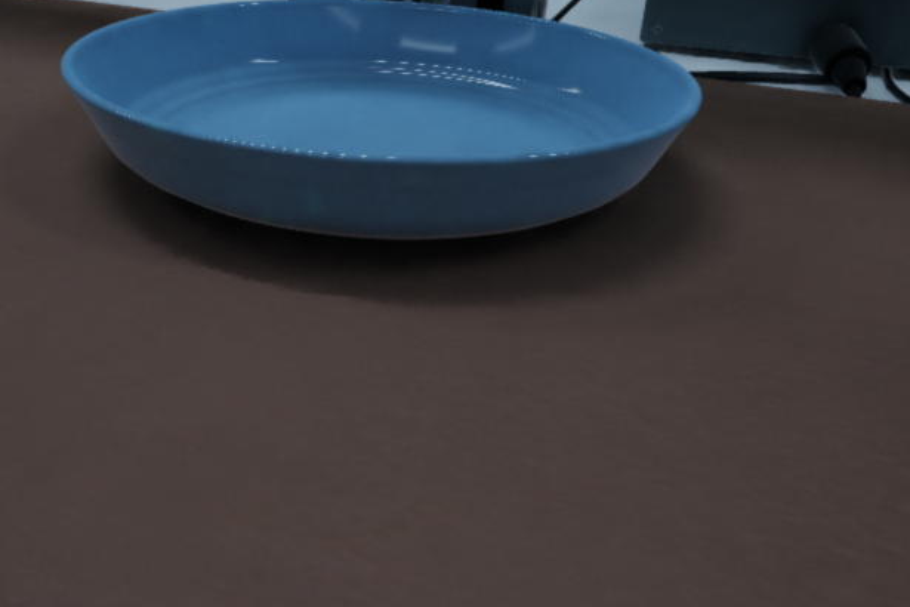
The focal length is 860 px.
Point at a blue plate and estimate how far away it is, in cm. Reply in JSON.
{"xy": [301, 101], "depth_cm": 33.0}
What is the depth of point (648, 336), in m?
0.194
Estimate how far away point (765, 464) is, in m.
0.157
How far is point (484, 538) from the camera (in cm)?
13.7
